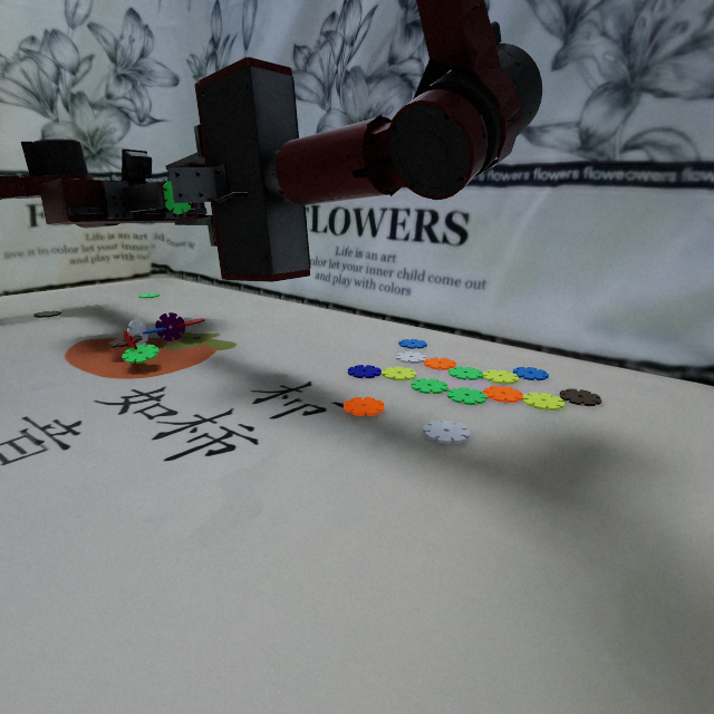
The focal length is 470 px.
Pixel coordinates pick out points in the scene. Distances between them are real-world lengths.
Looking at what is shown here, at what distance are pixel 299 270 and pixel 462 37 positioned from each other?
20.3 cm

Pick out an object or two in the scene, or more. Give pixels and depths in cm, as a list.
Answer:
- orange snowflake block (370, 407): 37.8 cm
- white snowflake block (444, 431): 34.1 cm

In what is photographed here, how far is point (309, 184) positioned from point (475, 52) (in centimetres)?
12.9

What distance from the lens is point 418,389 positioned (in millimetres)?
419

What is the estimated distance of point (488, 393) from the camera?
0.409 metres

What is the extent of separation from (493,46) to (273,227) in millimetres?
192

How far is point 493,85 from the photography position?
26.7cm

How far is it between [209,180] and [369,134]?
16.6 cm

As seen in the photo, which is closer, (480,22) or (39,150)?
(480,22)

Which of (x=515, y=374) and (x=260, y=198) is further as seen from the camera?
(x=515, y=374)

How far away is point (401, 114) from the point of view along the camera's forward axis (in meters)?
0.269

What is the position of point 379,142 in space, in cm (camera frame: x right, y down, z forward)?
(1.4, -13.1, 28.9)

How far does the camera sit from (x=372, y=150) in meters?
0.293

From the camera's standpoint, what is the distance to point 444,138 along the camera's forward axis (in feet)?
0.865

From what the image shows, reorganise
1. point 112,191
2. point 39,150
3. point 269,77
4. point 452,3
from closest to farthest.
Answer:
point 452,3
point 269,77
point 112,191
point 39,150

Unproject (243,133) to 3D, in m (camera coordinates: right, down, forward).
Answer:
(-0.086, -0.169, 0.358)

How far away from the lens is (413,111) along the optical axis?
263 mm

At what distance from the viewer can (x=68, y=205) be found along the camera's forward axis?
0.487m
